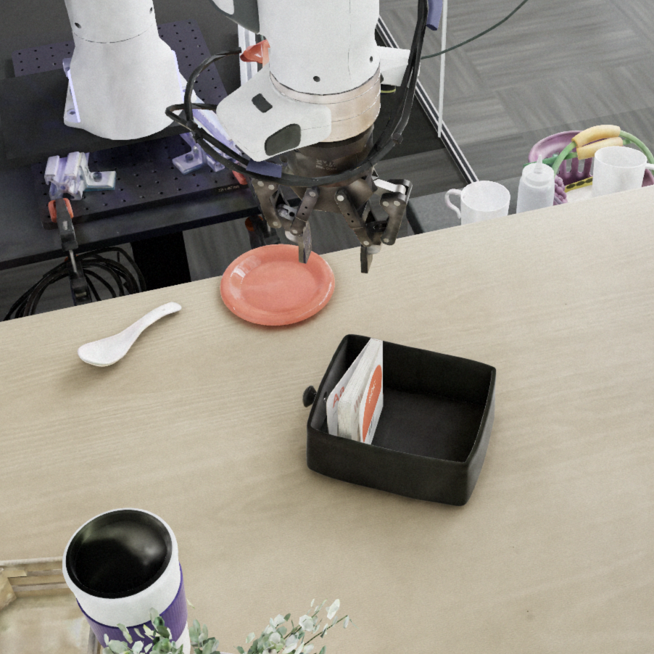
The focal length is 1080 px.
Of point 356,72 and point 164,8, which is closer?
point 356,72

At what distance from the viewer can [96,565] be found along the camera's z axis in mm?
845

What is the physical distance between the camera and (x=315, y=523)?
3.432ft

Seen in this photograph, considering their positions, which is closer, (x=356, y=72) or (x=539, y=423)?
(x=356, y=72)

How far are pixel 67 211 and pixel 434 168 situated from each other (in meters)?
1.465

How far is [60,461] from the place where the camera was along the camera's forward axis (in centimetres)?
111.2

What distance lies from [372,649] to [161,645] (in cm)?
23.7

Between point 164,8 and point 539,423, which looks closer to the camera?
point 539,423

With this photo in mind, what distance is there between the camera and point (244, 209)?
147.2 centimetres

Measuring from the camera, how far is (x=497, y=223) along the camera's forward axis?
4.416 ft

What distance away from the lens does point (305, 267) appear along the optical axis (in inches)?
51.11

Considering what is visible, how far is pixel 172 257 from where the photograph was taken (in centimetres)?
159.7

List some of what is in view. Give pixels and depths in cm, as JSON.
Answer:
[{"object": "red plate", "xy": [296, 288], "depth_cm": 127.3}, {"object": "white spoon", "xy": [97, 356], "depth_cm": 120.5}, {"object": "alphabet booklet", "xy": [365, 380], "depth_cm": 103.4}, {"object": "white mug", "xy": [477, 203], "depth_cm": 165.1}, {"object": "black box", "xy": [449, 439], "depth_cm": 110.1}]

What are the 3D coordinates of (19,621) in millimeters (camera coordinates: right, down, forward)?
(-278, 266, 978)

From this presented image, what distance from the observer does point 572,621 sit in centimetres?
96.2

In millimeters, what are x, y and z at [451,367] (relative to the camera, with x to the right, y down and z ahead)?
(129, 42, 1114)

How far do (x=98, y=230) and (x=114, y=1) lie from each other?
298 millimetres

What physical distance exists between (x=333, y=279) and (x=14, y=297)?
4.519 ft
